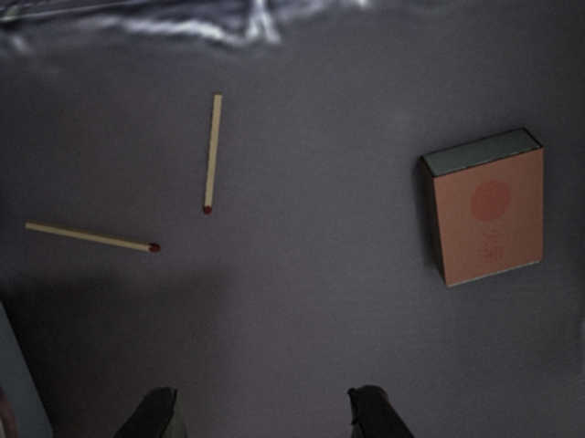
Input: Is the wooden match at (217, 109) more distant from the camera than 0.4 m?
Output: No
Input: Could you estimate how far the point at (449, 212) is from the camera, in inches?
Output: 8.0 in from the camera.
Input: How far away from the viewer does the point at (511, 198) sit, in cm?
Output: 20.4 cm, roughly.
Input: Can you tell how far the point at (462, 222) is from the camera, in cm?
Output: Roughly 20.6 cm.
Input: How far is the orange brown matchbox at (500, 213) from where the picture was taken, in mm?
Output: 206 mm, roughly.
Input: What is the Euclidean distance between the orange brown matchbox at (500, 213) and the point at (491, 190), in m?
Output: Best guess: 0.011 m.
